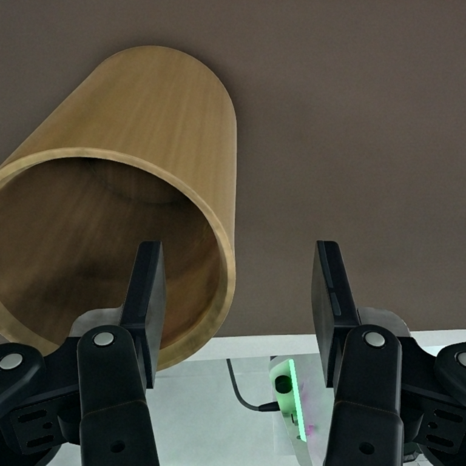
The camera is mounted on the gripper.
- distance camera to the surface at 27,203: 18.7 centimeters
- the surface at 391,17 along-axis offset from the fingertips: 12.6 centimeters
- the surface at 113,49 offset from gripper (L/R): Left by 5.8 centimeters
